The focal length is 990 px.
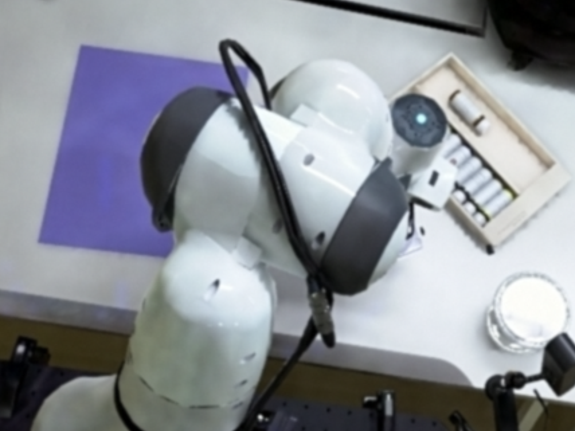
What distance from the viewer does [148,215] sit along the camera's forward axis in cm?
148.0

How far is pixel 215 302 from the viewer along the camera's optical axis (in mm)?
728

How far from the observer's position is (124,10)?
1.602 meters

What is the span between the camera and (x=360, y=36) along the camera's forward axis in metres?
1.622

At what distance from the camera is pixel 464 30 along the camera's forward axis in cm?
177.2

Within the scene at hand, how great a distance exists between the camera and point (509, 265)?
4.919ft

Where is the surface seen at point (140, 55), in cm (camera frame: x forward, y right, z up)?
(157.1, -22.5, 24.8)

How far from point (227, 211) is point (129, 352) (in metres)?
0.148

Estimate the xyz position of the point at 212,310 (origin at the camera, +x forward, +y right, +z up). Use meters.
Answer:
(0.728, -0.053, -0.069)

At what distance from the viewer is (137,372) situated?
790 mm

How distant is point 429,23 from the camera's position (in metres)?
1.770

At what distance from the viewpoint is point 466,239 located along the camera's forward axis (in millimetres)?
1509

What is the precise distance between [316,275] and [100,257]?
30.43 inches

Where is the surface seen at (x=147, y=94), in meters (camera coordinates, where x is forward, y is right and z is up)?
(1.550, -0.212, 0.185)
